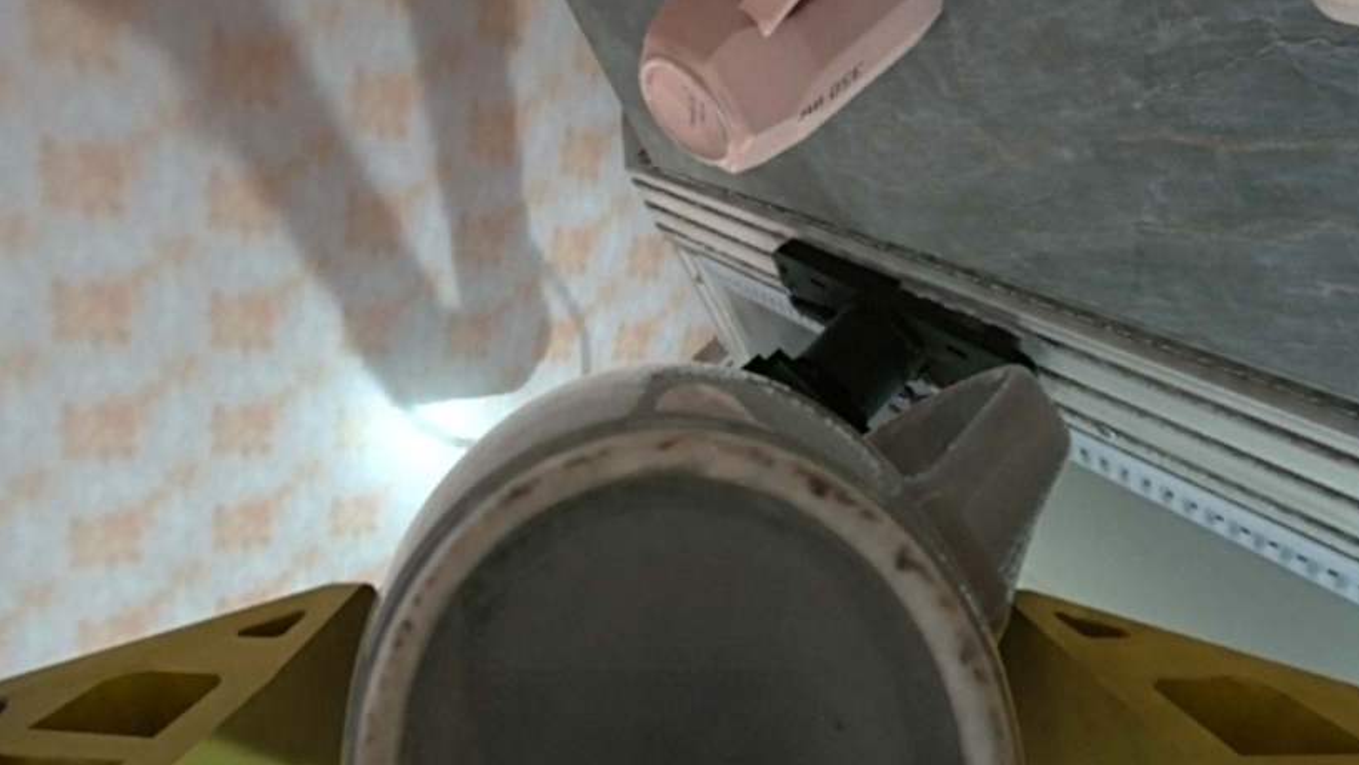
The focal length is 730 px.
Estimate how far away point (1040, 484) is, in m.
0.094
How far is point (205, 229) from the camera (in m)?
0.526
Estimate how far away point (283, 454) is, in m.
0.617
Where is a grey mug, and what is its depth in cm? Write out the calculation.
Location: (597, 674)
Edge pixels: (343, 748), (1022, 755)
Apparent size = √((1022 − 343)² + (755 − 748)²) = 679 px
Real size ≈ 5.3 cm
Distance = focal length × real size / apparent size = 730 × 5.3 / 679 = 5.7 cm
